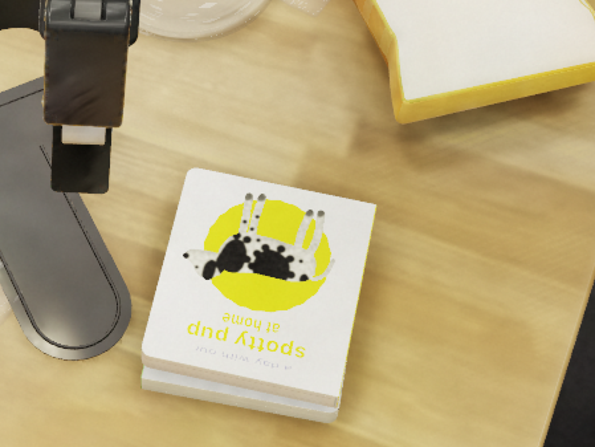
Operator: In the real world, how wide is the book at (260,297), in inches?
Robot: ~3.5 inches
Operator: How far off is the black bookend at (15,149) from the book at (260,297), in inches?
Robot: ~5.9 inches
